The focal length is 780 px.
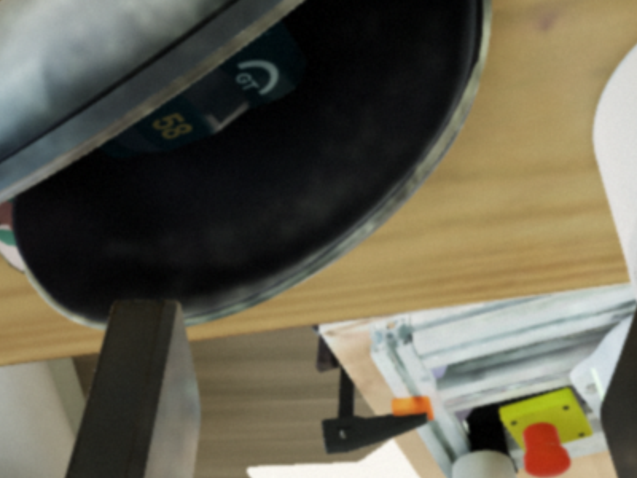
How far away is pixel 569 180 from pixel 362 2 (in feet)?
0.326

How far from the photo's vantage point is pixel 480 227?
276 millimetres

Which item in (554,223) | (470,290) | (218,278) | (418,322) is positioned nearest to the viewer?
(218,278)

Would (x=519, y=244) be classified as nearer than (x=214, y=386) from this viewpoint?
Yes

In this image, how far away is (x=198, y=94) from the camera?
8.18 inches

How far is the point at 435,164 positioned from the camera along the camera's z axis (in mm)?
189

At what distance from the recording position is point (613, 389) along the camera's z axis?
9.0cm

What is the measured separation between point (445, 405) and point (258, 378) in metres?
1.207

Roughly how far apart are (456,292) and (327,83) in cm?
11.3

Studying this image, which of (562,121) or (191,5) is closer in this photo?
(191,5)

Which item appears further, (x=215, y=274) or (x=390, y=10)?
(x=215, y=274)

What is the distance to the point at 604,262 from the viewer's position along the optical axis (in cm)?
28.8

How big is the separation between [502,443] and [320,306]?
1.781 ft

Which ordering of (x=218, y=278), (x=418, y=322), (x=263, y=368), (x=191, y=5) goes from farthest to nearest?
(x=263, y=368) > (x=418, y=322) > (x=218, y=278) > (x=191, y=5)

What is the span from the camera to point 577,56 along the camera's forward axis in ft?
0.751

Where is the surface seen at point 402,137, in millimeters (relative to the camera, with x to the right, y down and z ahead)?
(23, -27, 209)

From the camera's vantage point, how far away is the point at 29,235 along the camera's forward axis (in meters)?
0.251

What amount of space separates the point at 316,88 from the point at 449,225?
0.263 feet

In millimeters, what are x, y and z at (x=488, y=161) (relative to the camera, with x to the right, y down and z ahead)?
(56, -26, 256)

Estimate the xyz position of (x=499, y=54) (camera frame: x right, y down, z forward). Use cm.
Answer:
(5.3, -5.4, 22.9)

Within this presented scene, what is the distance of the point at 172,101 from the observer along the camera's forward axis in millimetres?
207

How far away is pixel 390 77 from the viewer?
21.3cm

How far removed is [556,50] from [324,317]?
138 mm
